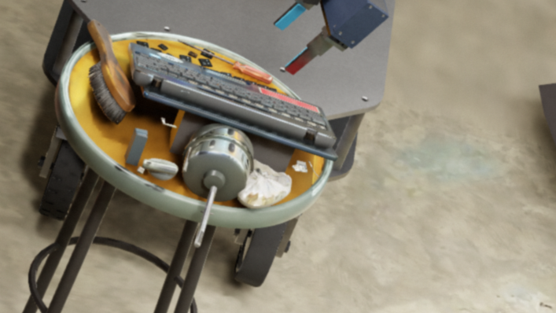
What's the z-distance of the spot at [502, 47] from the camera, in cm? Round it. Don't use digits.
four hundred ninety-three centimetres
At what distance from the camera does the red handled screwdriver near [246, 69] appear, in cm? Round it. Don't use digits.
three hundred forty-five centimetres
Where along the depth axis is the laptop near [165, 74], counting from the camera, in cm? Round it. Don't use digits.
three hundred twenty centimetres
